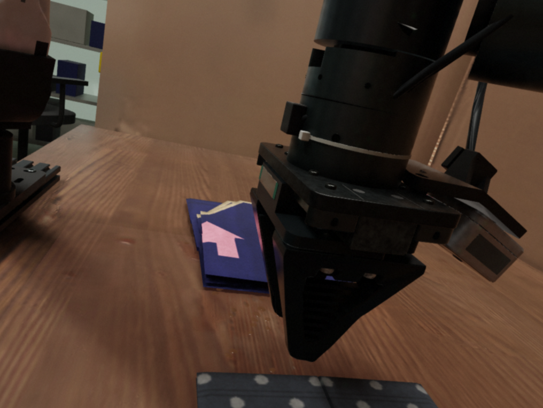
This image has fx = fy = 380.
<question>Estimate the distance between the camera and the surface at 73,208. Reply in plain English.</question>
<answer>The depth is 42.2 cm.</answer>
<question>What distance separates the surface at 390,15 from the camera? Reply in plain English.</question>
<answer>Estimated at 14.9 cm.</answer>
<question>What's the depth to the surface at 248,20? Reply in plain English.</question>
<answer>Somewhere near 84.6 cm.</answer>
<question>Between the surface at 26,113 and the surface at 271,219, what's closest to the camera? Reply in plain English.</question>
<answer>The surface at 271,219, by the look of it.</answer>
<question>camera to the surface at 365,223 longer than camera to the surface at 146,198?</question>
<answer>Nope.</answer>
